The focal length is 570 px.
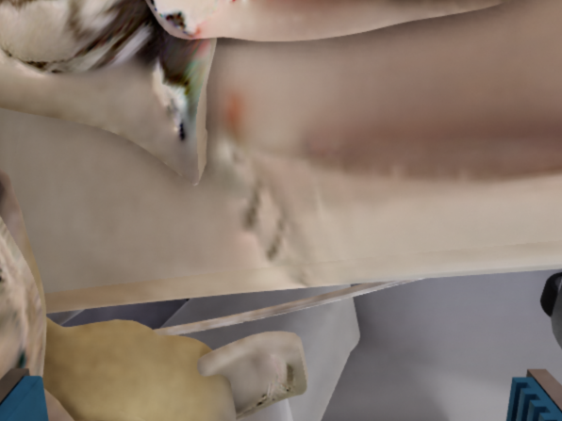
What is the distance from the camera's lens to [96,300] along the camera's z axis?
24.8 centimetres

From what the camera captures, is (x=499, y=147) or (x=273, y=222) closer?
(x=499, y=147)

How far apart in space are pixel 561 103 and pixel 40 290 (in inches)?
5.99

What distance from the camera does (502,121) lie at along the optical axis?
17.5 centimetres

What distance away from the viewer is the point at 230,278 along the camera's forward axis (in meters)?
0.222

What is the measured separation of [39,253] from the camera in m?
0.248

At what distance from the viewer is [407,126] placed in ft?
0.604

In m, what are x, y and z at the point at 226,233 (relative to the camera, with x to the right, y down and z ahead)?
(-0.021, 0.009, 0.216)

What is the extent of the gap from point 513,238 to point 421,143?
4.3cm

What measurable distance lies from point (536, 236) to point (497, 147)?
0.104 ft

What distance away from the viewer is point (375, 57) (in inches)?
7.15

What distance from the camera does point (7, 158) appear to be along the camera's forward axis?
0.239 m

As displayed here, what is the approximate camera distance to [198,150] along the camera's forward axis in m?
0.190

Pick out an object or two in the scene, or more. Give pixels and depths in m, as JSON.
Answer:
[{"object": "thin off-white strip", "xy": [232, 321], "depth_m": 0.281}]

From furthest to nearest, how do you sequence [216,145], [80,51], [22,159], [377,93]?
1. [22,159]
2. [216,145]
3. [377,93]
4. [80,51]

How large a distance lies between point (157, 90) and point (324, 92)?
54 mm

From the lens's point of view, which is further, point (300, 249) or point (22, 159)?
point (22, 159)

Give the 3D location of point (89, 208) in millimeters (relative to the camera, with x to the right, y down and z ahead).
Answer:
(-78, 0, 233)
